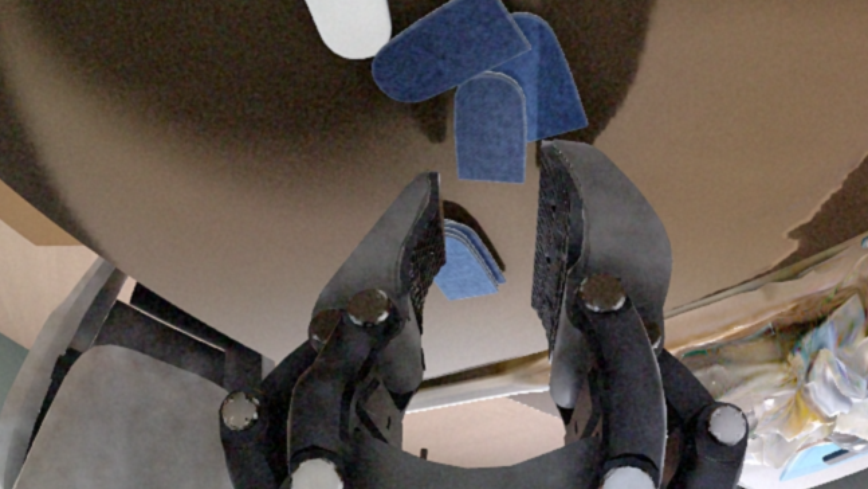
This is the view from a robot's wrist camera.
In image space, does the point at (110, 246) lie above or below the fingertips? below
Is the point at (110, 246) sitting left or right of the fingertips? left
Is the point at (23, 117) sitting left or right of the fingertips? left
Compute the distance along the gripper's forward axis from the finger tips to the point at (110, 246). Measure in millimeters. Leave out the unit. 8
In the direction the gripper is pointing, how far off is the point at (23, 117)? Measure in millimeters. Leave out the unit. 8
